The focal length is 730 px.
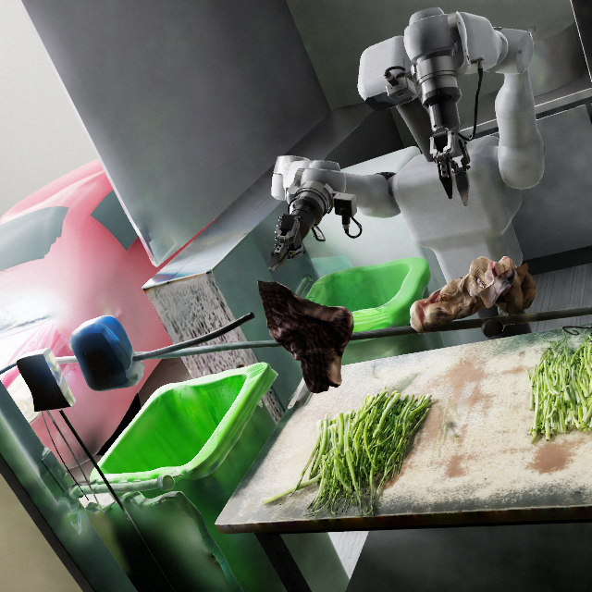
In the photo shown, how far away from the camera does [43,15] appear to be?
2558 millimetres

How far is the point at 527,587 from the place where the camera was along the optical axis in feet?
5.883

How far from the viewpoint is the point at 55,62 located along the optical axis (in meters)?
2.565

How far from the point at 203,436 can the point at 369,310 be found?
0.727 metres

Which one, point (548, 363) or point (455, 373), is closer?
point (548, 363)

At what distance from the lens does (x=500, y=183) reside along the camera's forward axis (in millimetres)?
1867

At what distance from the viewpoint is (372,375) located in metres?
2.053

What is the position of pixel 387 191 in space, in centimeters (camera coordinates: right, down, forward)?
(25.3, -28.9, 203.5)

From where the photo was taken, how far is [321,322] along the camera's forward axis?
1313 mm

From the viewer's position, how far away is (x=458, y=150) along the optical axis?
1.284 m

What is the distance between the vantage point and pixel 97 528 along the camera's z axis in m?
1.958

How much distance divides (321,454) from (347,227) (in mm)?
588

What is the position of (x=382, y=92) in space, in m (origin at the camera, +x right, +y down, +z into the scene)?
(0.215, -0.506, 1.819)

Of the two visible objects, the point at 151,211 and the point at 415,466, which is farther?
the point at 151,211

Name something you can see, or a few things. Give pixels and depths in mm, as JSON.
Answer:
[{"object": "purple plaid cloth", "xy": [330, 326], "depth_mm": 1319}]

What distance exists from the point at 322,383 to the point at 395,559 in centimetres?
92.0

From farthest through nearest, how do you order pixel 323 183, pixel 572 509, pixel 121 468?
1. pixel 121 468
2. pixel 323 183
3. pixel 572 509

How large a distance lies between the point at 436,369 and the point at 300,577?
63.1cm
